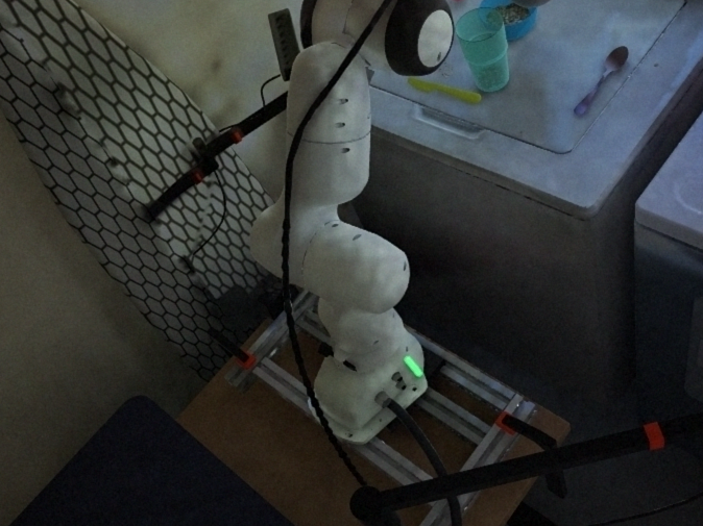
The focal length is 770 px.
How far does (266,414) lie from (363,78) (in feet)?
2.364

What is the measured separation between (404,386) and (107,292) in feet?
2.137

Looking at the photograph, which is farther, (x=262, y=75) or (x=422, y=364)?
(x=262, y=75)

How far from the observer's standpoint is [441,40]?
0.927 meters

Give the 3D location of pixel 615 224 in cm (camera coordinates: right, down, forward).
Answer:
(47.6, -6.9, 137.2)

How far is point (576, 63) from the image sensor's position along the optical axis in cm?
143.6

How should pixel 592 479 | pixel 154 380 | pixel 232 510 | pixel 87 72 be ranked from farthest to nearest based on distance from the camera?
pixel 592 479, pixel 154 380, pixel 87 72, pixel 232 510

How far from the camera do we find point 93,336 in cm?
156.9

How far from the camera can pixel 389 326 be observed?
1.208m

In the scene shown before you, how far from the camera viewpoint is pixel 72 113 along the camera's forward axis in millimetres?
1266

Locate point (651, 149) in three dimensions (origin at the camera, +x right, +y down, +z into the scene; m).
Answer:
(0.532, -0.202, 1.351)

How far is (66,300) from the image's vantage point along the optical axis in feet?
4.863

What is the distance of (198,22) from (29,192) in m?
0.439

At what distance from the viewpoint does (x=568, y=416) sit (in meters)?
2.012

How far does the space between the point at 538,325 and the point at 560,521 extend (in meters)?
0.501

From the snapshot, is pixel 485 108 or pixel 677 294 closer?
pixel 677 294

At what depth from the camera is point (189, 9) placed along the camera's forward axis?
4.645ft
